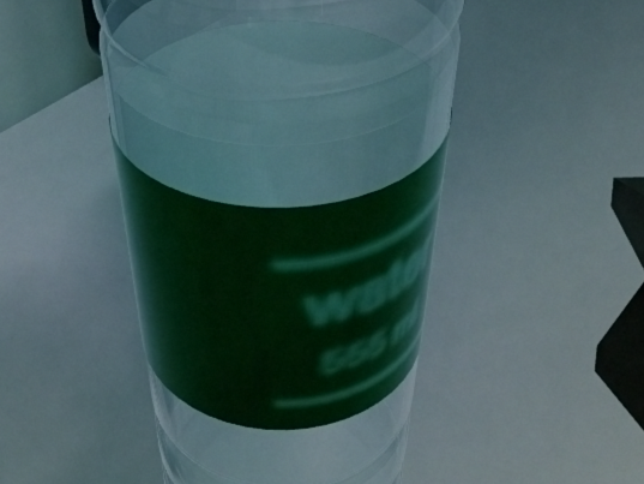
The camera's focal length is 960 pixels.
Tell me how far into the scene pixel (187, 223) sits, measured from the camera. 15.7cm
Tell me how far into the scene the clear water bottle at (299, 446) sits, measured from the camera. 19.0cm
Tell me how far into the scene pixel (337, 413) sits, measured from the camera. 18.6cm
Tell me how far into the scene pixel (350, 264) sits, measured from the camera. 16.2cm
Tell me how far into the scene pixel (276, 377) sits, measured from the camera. 17.6cm
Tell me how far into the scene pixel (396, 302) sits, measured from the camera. 17.6cm
